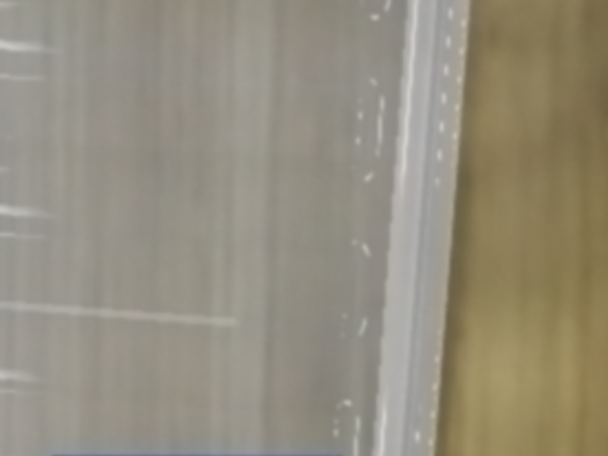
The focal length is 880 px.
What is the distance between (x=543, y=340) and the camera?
0.31 m

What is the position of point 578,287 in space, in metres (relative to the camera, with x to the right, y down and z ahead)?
(0.090, 0.020, 0.312)

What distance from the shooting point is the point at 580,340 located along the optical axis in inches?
12.28

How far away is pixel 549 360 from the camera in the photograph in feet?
1.02

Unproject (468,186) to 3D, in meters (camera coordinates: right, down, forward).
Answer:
(0.054, -0.014, 0.308)

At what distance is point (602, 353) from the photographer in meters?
0.31

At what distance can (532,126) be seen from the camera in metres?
0.31

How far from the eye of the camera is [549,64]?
0.31 metres

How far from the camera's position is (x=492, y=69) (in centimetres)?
30.9

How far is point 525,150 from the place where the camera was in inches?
12.19

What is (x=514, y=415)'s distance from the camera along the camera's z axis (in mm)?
310

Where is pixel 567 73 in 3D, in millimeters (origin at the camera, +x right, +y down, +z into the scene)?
(86, -51, 311)
